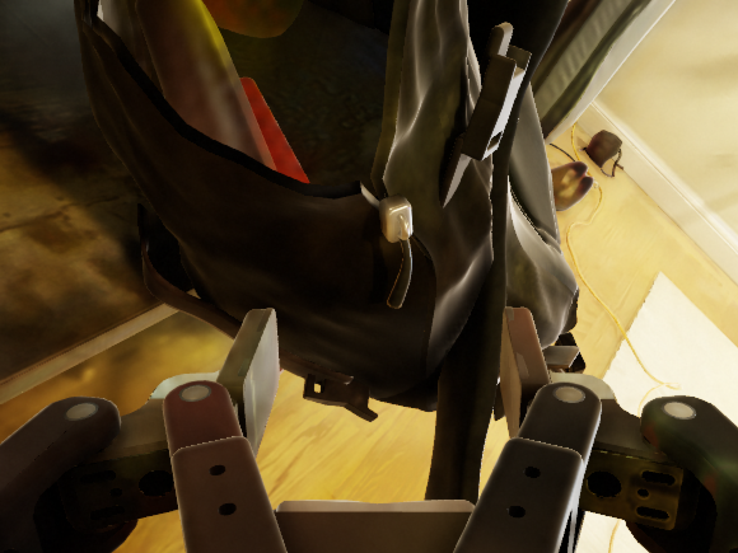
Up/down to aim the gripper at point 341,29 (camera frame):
Up.
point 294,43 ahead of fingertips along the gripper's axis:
331 millimetres.
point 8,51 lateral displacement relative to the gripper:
166 millimetres left.
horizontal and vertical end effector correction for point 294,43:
68 millimetres left; 41 millimetres up.
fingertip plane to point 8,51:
165 millimetres.
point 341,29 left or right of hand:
Left.
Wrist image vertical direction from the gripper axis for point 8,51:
Up.
